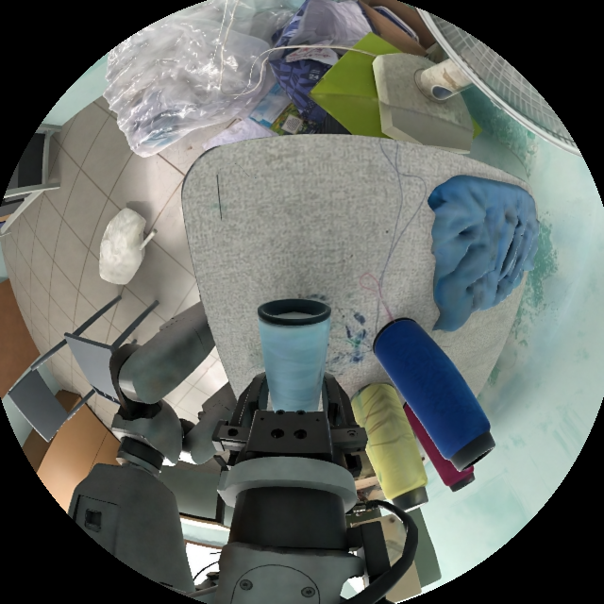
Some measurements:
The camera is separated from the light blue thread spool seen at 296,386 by 14.1cm.
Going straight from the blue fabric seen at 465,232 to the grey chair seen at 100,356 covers 101.6cm.
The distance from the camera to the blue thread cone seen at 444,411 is 12.5cm.
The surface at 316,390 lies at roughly 15.1cm from the camera.
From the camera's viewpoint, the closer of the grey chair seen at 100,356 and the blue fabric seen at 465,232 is the blue fabric.
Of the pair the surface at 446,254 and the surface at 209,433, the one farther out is the surface at 209,433.
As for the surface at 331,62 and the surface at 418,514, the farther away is the surface at 331,62.
